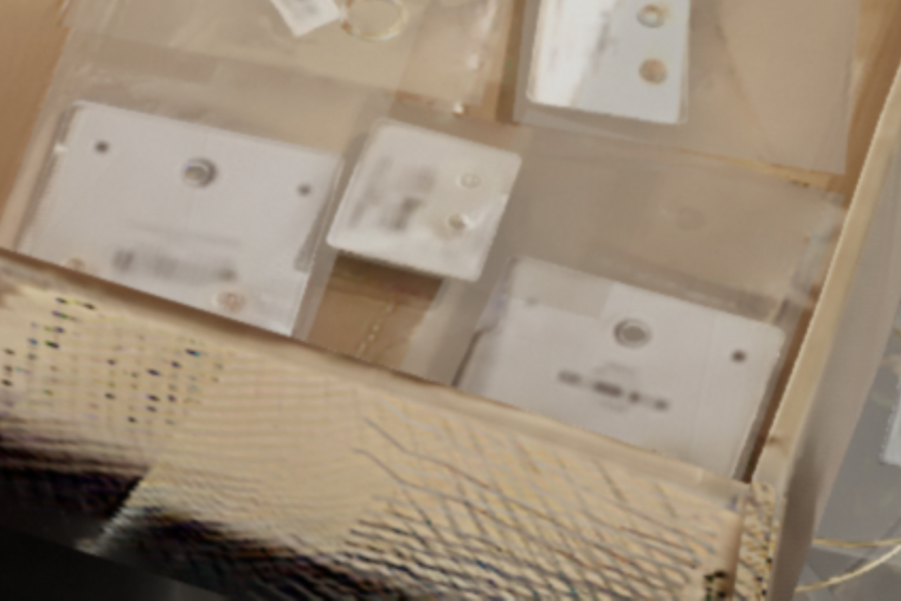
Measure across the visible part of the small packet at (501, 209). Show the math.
True size ≈ 5.9 cm
Opposite edges: (335, 168), (630, 242)
Apparent size = √((630 - 335)² + (242 - 168)²) = 304 px
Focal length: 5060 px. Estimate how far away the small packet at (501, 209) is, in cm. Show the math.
Depth = focal length · true size / apparent size = 5060 · 5.9 / 304 = 98.2 cm
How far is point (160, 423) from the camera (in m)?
0.888
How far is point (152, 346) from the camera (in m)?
0.874
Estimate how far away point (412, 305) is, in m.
0.960
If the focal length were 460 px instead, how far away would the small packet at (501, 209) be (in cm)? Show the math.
Depth = focal length · true size / apparent size = 460 · 5.9 / 304 = 8.9 cm
